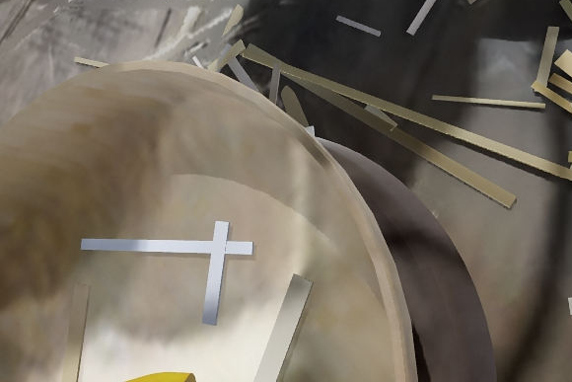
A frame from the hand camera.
how much further forward from the jaw tips to the white bamboo offcuts near (213, 301)
Report lengths in centimeters. Leave out the unit.
Answer:
8
Which side of the fingers is the white bamboo offcuts near (213, 301) on, and how far over? Report lengths in centimeters. Leave out the unit. Positive means right.
Answer:
-4
How much lateral travel brings the tool tip in line with the spot at (164, 343)? Report lengths in centimeters. Leave out the unit. Count right as positive.
Answer:
-5
How far apart are the fingertips and the flat bamboo offcut near (274, 368)? Report lengths in centimeters. Leave out the unit.
Answer:
8
quick check: the spot at (210, 369) left or right of the tool tip
Answer:
left
find the forward offset of the spot at (164, 343) from the fingertips along the gripper's pointing direction
Report lengths in centimeters. Leave out the unit.
Answer:
8
Is the spot at (266, 217) on the gripper's line, within 5 cm?
Answer:
yep
